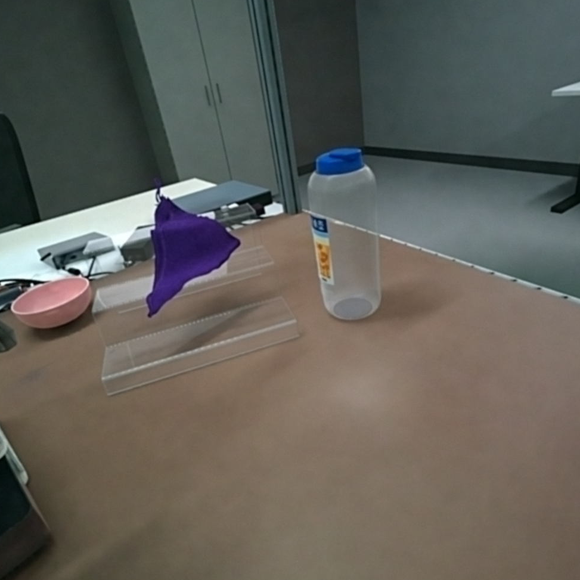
| Euclidean distance the purple towel at pixel [179, 256] to the spot at [313, 454] | 384 mm |
| depth reading for the translucent bottle at pixel [338, 213] | 552 mm |
| the pink bowl at pixel [57, 294] ↔ the translucent bottle at pixel [338, 213] distance | 607 mm |
| camera range to the purple towel at pixel [179, 256] | 673 mm |
| the pink bowl at pixel [57, 294] range from camera | 829 mm |
| the spot at [295, 208] depth beyond the spot at [313, 454] | 692 mm |
| the spot at [27, 436] range from camera | 532 mm |
| the spot at [270, 28] depth (from camera) | 930 mm |
